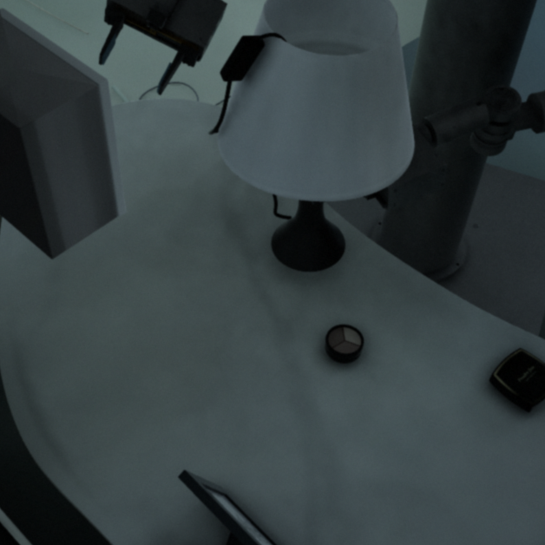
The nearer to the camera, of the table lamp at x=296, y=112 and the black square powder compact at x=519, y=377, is the table lamp.
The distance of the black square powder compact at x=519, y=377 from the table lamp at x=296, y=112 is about 44.3 cm.
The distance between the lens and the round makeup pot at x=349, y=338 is 106.0 cm.
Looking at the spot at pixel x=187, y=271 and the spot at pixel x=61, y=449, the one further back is the spot at pixel x=187, y=271.
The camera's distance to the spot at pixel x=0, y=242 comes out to 116.7 cm.
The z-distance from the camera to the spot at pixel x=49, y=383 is 102.1 cm.
